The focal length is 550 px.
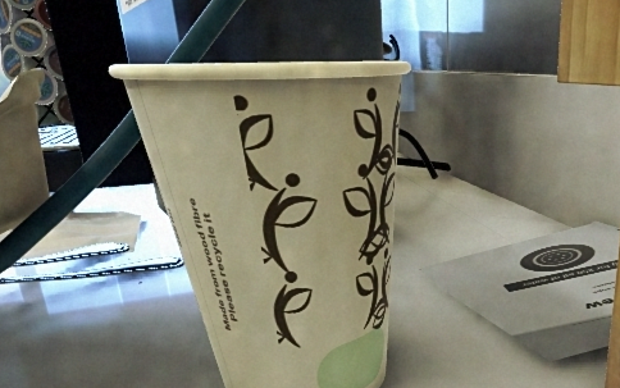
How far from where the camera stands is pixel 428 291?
28.0 centimetres

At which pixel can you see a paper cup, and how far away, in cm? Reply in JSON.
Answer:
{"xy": [306, 277], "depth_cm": 16.6}

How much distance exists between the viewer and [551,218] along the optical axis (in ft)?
1.269

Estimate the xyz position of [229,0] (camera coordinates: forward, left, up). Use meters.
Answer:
(0.221, 0.026, 0.069)

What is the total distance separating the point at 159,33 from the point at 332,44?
4.20 inches

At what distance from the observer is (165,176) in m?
0.171

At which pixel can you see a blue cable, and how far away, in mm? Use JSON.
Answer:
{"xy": [1, 252], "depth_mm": 225}

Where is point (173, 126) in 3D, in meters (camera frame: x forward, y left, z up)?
(0.159, 0.033, 0.017)

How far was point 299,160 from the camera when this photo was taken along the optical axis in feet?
0.506

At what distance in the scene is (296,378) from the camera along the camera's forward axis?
178mm

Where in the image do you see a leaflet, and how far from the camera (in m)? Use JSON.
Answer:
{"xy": [557, 300], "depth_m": 0.235}

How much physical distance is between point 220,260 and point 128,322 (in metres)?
0.135

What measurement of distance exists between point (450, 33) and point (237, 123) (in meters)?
0.481

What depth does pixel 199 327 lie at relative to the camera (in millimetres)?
269

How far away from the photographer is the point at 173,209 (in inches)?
6.91

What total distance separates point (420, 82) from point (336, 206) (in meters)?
0.495

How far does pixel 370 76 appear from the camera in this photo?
0.155 meters
